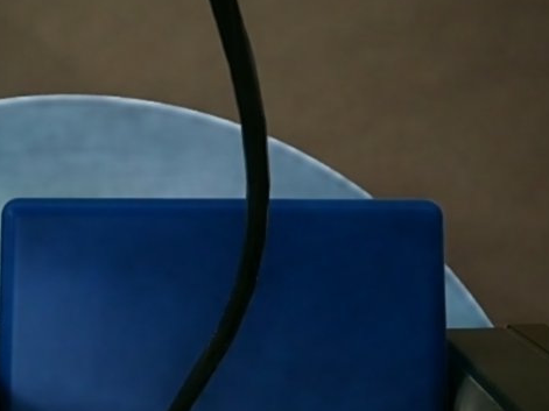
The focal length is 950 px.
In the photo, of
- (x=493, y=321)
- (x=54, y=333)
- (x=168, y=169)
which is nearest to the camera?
(x=54, y=333)

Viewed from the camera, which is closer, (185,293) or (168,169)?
(185,293)

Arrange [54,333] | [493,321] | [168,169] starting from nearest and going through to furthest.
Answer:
1. [54,333]
2. [168,169]
3. [493,321]

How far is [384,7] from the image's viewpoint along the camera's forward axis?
26.6 cm

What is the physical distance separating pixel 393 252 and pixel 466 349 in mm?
17

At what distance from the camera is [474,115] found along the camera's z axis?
0.262 metres

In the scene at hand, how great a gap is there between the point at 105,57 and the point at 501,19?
10.9cm

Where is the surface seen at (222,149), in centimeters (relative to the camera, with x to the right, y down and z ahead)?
(-1.0, -1.1, 18.3)

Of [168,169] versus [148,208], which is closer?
[148,208]

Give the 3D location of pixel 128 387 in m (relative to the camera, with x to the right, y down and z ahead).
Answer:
(-0.015, 0.019, 0.100)

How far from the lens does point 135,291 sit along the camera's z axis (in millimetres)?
101

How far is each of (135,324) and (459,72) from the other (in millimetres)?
182

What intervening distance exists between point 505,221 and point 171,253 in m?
0.172

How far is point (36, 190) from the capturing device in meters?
0.194

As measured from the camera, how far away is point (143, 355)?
0.329 feet

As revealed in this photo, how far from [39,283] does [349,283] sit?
3.3 centimetres

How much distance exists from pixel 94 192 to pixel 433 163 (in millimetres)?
103

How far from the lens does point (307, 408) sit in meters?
0.100

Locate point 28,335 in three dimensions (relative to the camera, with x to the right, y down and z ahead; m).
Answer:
(-0.026, 0.014, 0.100)

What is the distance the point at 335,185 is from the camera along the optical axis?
179mm

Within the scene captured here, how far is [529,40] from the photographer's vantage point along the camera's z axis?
0.874 feet

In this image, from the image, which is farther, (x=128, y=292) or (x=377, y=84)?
(x=377, y=84)

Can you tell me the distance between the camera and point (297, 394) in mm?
101
